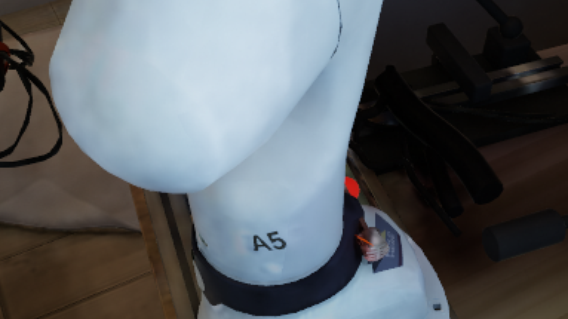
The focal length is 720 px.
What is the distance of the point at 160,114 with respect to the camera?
0.300 meters

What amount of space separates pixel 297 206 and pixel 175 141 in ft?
0.509

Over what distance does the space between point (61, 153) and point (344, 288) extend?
150.3 centimetres

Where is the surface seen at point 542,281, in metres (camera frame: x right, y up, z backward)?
(0.260, -0.122, -0.714)

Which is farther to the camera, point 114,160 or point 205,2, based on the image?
point 114,160

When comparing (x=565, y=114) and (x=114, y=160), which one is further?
(x=565, y=114)

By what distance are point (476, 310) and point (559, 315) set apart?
80 millimetres

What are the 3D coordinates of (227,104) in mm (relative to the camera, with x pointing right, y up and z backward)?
(-24, 24, -311)

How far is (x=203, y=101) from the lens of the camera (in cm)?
30.3

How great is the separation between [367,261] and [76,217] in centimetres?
130.1

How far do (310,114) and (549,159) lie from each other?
1.592ft

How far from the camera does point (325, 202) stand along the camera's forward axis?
463 millimetres

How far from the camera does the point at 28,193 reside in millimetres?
1806

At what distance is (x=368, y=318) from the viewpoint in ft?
1.855

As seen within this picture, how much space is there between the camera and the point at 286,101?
347mm

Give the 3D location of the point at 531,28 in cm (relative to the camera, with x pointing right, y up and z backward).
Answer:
(61.3, 32.3, -177.5)

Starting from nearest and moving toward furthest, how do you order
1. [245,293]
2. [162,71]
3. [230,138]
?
1. [162,71]
2. [230,138]
3. [245,293]

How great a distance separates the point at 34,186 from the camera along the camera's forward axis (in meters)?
1.823

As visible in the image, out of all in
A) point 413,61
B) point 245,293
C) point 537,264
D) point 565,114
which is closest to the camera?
point 245,293

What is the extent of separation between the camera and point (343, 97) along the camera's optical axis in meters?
0.441

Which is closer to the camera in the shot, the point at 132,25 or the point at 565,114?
the point at 132,25

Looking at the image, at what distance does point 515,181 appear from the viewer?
809 mm

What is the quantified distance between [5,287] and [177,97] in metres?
1.478
